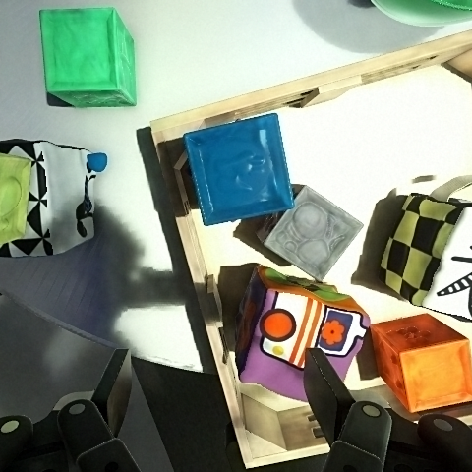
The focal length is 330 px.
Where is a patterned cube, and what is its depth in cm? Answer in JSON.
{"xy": [62, 220], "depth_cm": 23.9}
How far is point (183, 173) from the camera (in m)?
0.29
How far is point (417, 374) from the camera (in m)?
0.26
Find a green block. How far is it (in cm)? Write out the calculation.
Location: (82, 69)
Edge pixels: (85, 8), (90, 107)
Size in the image = √((90 − 85)² + (107 − 8)²) = 99 px
Actual size ≈ 7.4 cm
Depth = focal length × actual size ÷ size in the image = 330 × 7.4 ÷ 99 = 24.7 cm
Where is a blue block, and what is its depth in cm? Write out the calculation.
Location: (241, 162)
Edge pixels: (229, 122), (250, 217)
Size in the image = √((250 − 229)² + (217 − 122)²) = 97 px
Actual size ≈ 5.4 cm
Depth = focal length × actual size ÷ size in the image = 330 × 5.4 ÷ 97 = 18.4 cm
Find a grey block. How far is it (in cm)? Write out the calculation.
Location: (302, 239)
Edge pixels: (287, 260), (329, 199)
Size in the image = √((329 − 287)² + (260 − 199)²) = 74 px
Actual size ≈ 5.3 cm
Depth = focal length × actual size ÷ size in the image = 330 × 5.3 ÷ 74 = 23.6 cm
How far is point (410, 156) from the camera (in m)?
0.28
